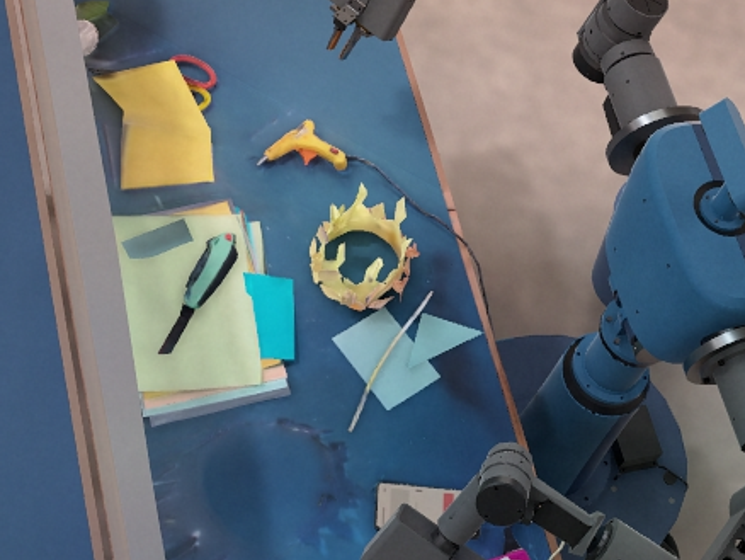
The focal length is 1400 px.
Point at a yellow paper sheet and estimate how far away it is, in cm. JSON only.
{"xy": [159, 120], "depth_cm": 230.1}
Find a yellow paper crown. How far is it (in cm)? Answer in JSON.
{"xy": [356, 302], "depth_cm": 222.5}
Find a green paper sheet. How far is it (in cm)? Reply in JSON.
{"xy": [216, 337], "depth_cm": 214.5}
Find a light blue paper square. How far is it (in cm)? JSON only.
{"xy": [369, 341], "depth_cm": 222.2}
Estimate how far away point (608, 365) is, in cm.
230.0
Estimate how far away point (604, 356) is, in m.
2.294
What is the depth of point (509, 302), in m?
3.204
